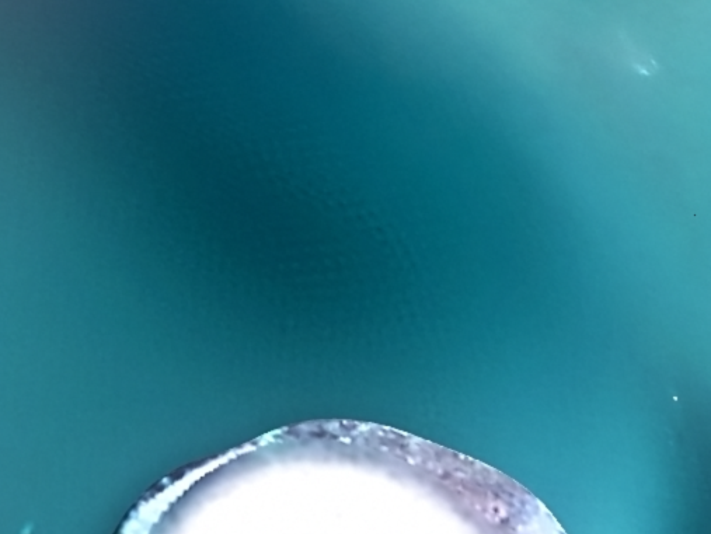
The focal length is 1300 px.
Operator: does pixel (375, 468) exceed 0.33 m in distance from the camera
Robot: no
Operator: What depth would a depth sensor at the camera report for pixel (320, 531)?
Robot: ~0.163 m
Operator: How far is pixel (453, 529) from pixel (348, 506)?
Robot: ~0.014 m
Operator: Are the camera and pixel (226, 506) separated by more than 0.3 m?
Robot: no
